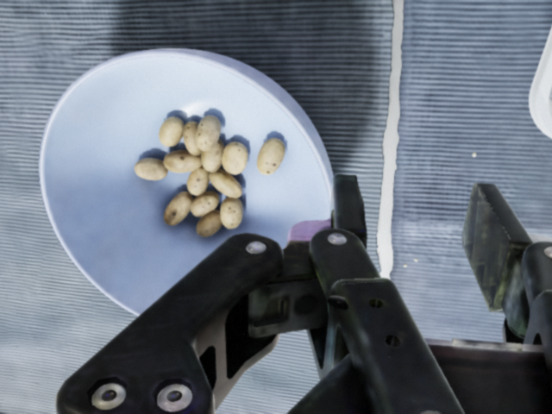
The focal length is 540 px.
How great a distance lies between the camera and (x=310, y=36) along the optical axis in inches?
11.28

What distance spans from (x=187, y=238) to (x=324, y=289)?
0.235 metres

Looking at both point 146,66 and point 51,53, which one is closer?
point 146,66

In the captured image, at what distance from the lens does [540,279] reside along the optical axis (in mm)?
112

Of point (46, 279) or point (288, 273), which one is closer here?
point (288, 273)

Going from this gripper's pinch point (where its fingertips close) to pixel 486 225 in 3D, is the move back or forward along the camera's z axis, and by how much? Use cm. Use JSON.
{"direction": "back", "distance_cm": 2.1}

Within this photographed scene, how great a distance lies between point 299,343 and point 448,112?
0.187 m

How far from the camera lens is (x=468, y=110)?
284 millimetres

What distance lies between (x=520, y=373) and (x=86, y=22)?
0.978ft

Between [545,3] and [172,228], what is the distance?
0.236 meters

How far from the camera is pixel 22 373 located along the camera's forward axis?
0.458 metres

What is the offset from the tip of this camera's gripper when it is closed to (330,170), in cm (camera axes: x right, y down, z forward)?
(-1.7, -1.6, 7.7)

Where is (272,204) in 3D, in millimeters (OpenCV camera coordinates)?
(-2, -1, 325)

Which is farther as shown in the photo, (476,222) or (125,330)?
(476,222)

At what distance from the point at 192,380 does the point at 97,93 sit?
0.219 metres

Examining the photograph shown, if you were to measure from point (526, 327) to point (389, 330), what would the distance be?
0.181ft

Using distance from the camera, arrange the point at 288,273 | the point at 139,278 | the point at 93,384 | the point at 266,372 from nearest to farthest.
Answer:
1. the point at 93,384
2. the point at 288,273
3. the point at 139,278
4. the point at 266,372

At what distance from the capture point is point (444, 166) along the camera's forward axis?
299 mm

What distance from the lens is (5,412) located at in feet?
1.582

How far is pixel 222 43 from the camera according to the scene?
0.982ft

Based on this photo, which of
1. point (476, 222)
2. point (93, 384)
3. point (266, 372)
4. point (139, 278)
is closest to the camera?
point (93, 384)

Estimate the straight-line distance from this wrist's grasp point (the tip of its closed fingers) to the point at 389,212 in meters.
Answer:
0.155

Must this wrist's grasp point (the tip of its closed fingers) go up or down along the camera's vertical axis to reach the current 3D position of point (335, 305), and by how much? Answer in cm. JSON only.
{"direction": "down", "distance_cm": 1.8}

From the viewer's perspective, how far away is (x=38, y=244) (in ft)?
1.289

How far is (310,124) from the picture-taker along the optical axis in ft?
0.798

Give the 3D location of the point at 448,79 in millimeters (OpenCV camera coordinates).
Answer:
(89, -66, 279)

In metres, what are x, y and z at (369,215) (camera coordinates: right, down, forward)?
(0.056, 0.005, 0.321)
